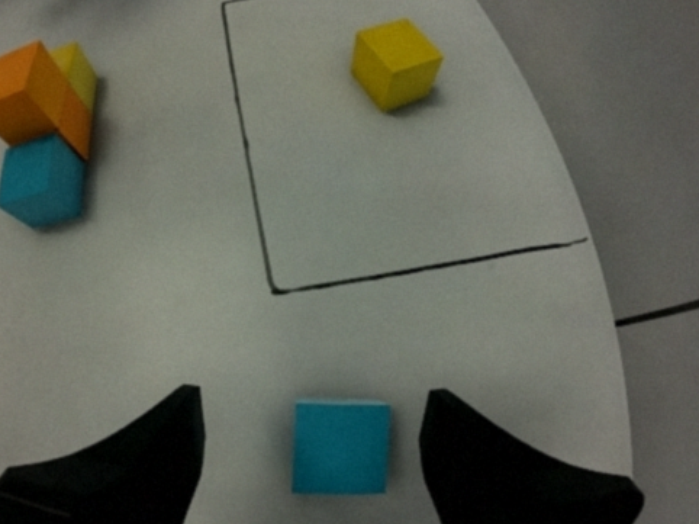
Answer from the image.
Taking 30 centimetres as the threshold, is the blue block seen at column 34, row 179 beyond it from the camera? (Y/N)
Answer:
N.
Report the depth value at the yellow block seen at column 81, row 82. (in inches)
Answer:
8.2
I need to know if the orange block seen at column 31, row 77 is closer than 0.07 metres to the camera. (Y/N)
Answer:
N.
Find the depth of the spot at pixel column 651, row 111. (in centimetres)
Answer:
16.5
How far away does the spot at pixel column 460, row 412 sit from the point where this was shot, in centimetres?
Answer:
9.6
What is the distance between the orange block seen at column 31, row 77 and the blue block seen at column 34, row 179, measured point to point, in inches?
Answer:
2.3
